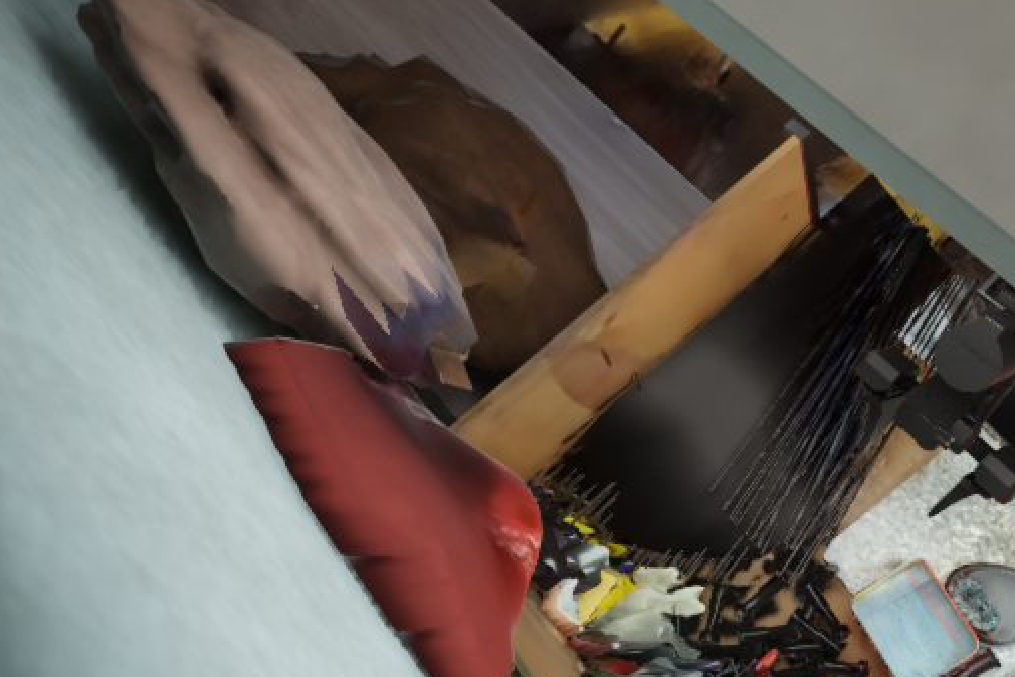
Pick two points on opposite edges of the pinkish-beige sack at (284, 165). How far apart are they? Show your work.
Physical size ≈ 20.2 cm
Opposite edges: (198, 244), (343, 112)
Size in pixels = √((343 − 198)² + (244 − 112)²) = 196 px
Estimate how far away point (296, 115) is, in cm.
100.1
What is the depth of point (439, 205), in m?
1.264
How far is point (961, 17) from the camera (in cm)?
37.8
